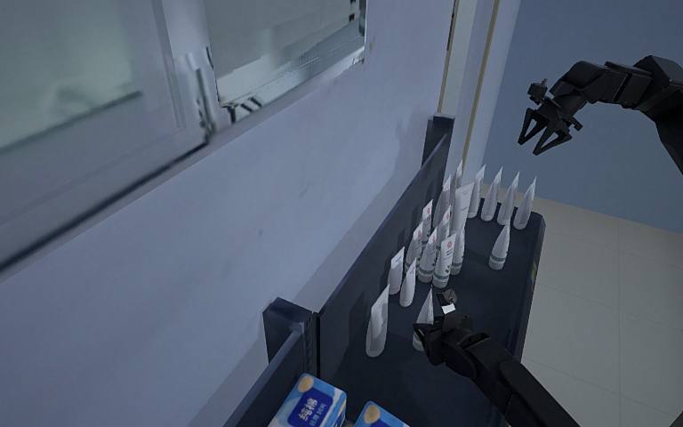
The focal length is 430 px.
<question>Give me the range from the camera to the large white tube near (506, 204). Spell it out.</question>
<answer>one thousand two hundred eighty-two millimetres</answer>
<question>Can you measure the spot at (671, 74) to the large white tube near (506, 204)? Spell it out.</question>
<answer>four hundred ninety-two millimetres</answer>
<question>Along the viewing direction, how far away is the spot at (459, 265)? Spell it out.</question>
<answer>one thousand one hundred twenty-four millimetres</answer>
